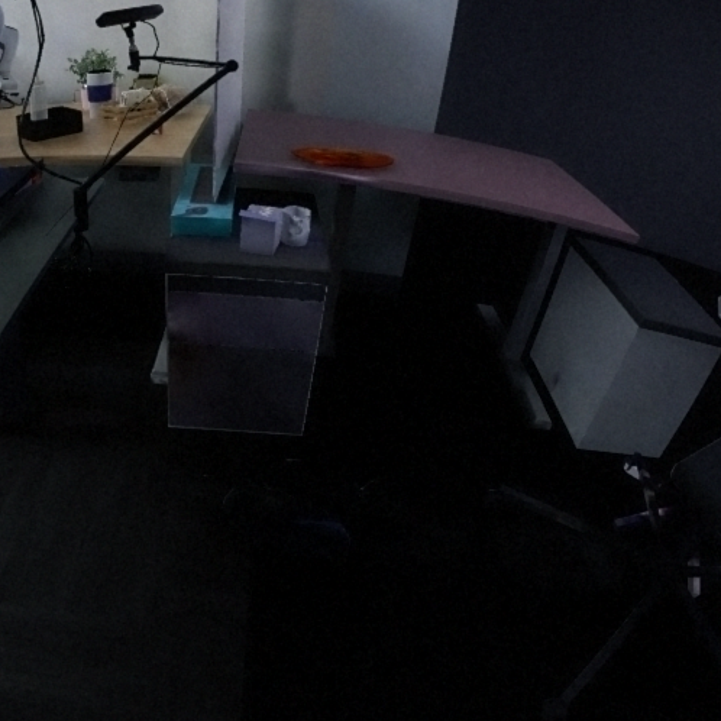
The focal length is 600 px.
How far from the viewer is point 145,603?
1.209m

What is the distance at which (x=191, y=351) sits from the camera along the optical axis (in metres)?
1.480

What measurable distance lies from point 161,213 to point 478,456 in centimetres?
153.0

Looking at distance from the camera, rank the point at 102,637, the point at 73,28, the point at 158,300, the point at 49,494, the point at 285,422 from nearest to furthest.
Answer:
1. the point at 102,637
2. the point at 49,494
3. the point at 285,422
4. the point at 73,28
5. the point at 158,300

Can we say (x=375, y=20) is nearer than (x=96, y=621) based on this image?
No

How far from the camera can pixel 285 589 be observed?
52.27 inches

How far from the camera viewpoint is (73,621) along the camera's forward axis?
112.0 centimetres

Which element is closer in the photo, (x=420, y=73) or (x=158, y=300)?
(x=420, y=73)

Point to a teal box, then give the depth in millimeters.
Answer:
[187, 213], 1435 millimeters

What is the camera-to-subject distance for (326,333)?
2.198m

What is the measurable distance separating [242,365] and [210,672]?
76.4 cm

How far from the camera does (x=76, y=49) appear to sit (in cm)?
186.2

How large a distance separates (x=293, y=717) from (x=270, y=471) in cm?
71.5

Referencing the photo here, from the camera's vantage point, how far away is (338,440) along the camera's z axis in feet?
5.895

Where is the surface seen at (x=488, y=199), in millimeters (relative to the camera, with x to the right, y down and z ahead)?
(356, -439, 1588)

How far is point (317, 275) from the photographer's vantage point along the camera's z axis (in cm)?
140.7

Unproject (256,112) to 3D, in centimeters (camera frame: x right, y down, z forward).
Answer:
(-33.3, -89.5, 201.7)

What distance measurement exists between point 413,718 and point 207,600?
539 mm
